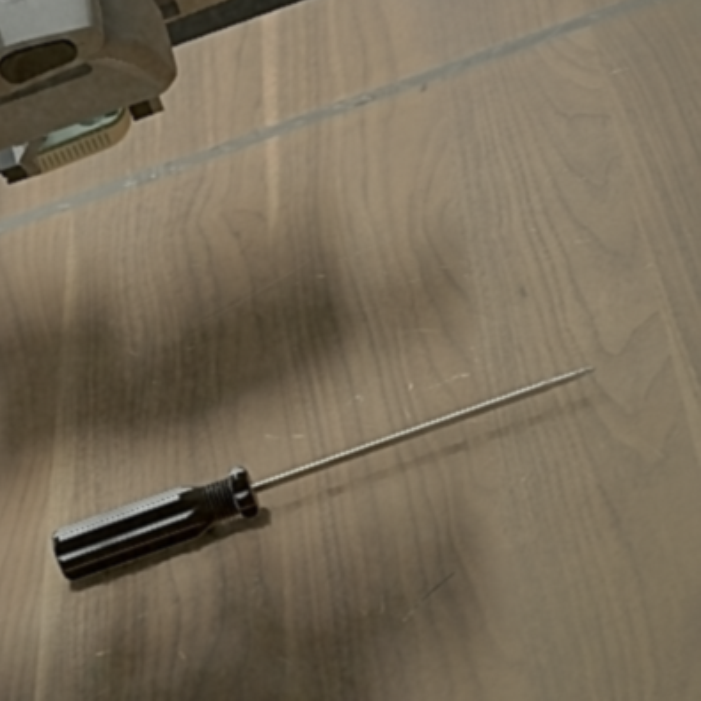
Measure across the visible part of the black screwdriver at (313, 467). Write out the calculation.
Actual size: about 23.9 cm
Edges: (56, 558), (596, 368)
Size in the image = sqrt((596 - 56)^2 + (558 - 368)^2) = 572 px
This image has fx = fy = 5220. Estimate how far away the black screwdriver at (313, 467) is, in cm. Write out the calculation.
Distance = focal length * actual size / size in the image = 5220 * 23.9 / 572 = 218.1 cm
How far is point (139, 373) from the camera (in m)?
2.409
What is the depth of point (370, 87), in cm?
268.8
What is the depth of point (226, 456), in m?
2.264
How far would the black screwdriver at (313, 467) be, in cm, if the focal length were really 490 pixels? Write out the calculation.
Distance = focal length * actual size / size in the image = 490 * 23.9 / 572 = 20.5 cm
